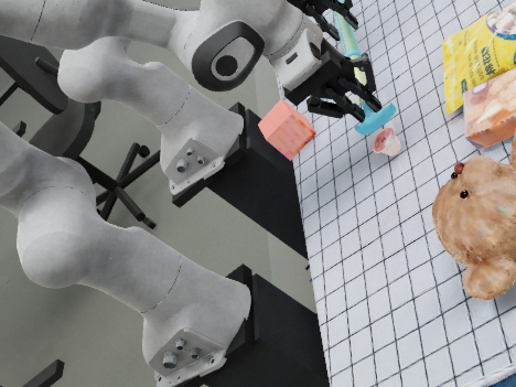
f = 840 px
Operator: check: width of the orange red cube < 0.038 m? (yes/no)
Robot: no
